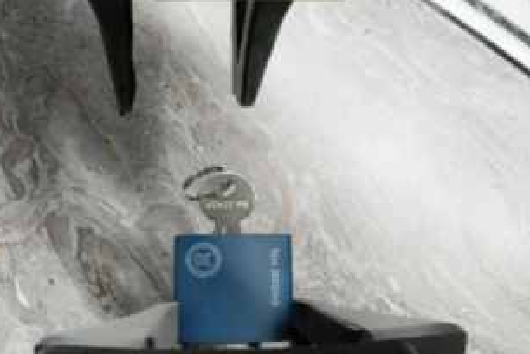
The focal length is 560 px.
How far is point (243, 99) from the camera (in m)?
0.173
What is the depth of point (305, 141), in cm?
25.2
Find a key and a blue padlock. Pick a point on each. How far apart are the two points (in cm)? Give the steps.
Key: pixel (245, 190), depth ≈ 17.9 cm
Blue padlock: pixel (252, 271), depth ≈ 16.4 cm
Offset across the image ≈ 2.3 cm
Depth offset = 17.9 - 16.4 = 1.5 cm
Straight-line distance = √(offset across the image² + depth offset²) = √(2.3² + 1.5²) = 2.7 cm
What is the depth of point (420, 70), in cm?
26.0
